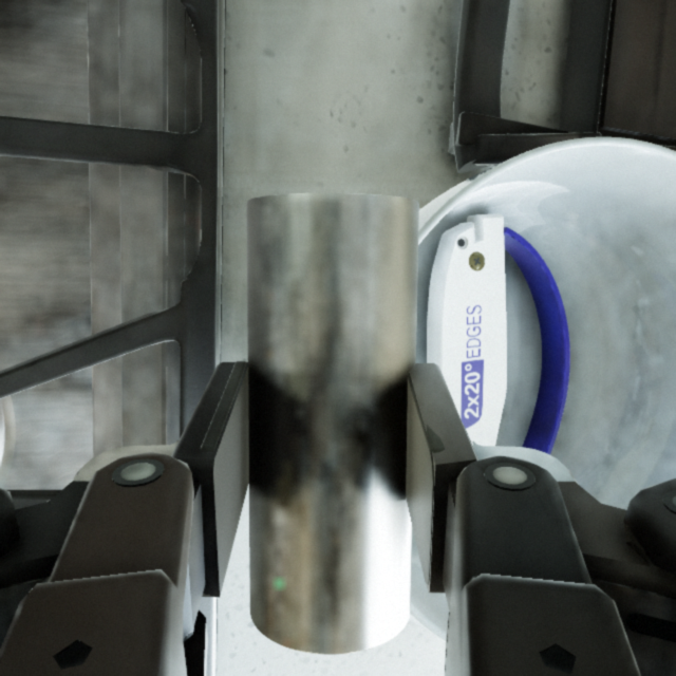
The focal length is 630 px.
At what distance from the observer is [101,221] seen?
276mm

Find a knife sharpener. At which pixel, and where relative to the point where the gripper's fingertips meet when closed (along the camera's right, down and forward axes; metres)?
[454, 338], offset (0.047, -0.014, 0.124)

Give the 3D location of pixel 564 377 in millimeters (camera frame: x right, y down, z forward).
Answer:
(94, 16, 259)

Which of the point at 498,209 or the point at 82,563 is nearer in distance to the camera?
the point at 82,563

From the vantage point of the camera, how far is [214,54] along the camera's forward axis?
0.742 feet

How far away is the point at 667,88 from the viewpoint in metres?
0.303

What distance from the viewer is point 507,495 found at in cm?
7.0

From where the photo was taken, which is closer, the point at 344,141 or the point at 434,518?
the point at 434,518

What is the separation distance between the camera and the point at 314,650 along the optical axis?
107 mm

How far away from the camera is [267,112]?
270 mm

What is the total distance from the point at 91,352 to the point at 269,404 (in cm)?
13.5

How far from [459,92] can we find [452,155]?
0.105 ft

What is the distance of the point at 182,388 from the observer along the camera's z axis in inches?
9.03

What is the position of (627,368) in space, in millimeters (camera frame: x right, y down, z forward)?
(132, 14, 285)

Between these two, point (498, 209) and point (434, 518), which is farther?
point (498, 209)

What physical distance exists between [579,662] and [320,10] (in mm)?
281

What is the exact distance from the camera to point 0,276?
10.86 inches

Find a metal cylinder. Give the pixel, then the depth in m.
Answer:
(344, 290), 0.100 m
